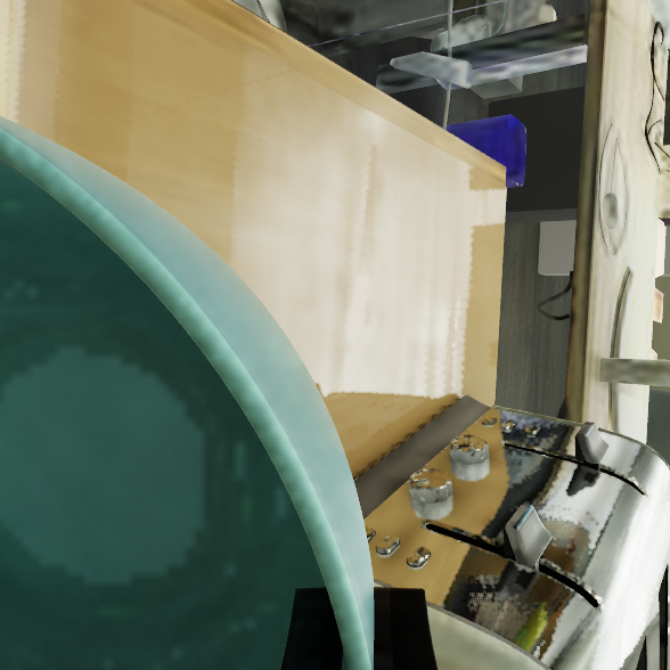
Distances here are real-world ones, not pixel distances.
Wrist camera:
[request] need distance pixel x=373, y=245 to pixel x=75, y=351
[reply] about 11.3 inches
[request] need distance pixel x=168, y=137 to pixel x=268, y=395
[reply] about 9.4 inches
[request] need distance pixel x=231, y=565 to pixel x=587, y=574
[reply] about 9.5 inches
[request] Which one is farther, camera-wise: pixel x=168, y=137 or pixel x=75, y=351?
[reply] pixel x=168, y=137
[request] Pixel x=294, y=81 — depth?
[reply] about 13.3 inches
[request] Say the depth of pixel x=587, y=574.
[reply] about 12.3 inches
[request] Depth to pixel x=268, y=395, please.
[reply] about 2.6 inches
